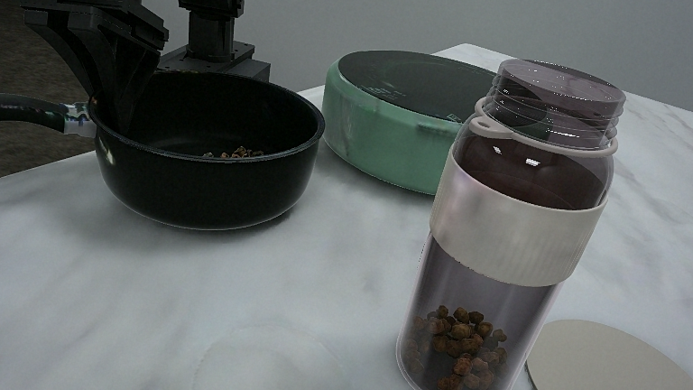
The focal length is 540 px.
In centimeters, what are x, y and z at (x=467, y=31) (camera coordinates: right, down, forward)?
(43.9, -59.3, 193.8)

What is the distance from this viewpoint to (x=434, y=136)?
0.50 meters

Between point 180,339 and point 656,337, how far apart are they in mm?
354

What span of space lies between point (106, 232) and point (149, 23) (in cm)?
17.2

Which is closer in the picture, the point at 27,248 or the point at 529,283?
the point at 529,283

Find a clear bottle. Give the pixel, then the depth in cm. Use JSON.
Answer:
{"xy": [488, 321], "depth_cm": 27.9}

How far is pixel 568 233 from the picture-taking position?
0.823 ft

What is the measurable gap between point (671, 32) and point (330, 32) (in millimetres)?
1235

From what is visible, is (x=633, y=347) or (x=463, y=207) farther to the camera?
(x=633, y=347)

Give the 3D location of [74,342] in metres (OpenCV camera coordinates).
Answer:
(-0.160, 0.087, 0.315)

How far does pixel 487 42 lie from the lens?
6.284 ft

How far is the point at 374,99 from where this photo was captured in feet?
1.73

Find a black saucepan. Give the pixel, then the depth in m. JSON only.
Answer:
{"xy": [214, 104], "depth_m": 0.548}

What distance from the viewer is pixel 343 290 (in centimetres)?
39.9

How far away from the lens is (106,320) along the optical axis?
33.4cm

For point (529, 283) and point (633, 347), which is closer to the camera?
point (529, 283)

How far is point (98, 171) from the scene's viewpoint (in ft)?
1.58

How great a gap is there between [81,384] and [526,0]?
72.67 inches

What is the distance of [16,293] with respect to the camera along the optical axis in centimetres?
34.0
